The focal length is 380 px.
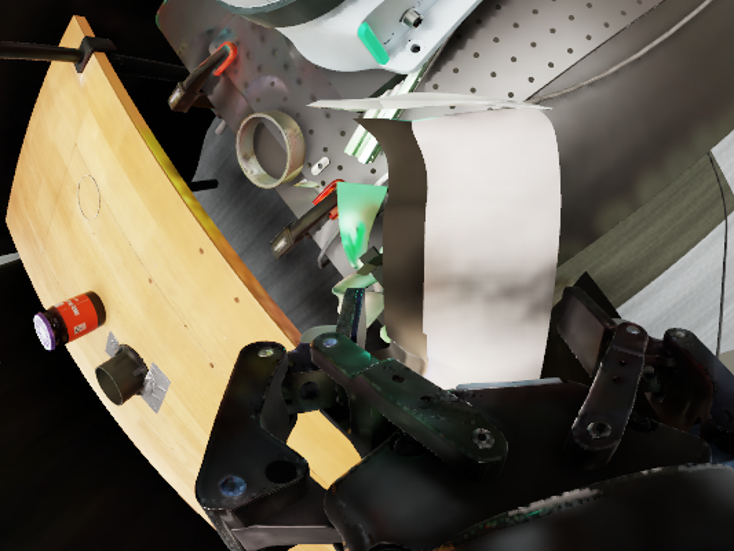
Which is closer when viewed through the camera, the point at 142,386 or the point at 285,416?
the point at 285,416

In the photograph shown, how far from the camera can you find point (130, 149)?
47.0 centimetres

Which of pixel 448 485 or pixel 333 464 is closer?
pixel 448 485

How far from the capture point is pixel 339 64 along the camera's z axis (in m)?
0.293

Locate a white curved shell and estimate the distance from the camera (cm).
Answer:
[467, 314], 17.0 cm

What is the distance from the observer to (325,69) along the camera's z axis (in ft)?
1.024

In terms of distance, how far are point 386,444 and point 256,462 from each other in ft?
0.094

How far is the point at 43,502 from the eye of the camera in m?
0.580

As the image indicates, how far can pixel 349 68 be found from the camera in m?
0.300

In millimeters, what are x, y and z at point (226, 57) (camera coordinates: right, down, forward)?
(-166, -250, 374)

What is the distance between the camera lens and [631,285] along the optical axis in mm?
1068

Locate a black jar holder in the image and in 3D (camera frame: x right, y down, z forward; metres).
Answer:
[112, 373], at (-0.435, 0.171, 0.542)

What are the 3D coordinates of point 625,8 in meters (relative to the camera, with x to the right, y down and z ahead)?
(0.247, -0.254, 0.244)

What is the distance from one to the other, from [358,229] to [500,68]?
0.206 meters

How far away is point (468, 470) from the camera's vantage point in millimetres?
66

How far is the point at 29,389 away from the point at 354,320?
117.4 cm

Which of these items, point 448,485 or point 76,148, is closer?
point 448,485

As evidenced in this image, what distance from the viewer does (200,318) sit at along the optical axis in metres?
0.508

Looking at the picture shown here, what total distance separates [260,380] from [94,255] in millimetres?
661
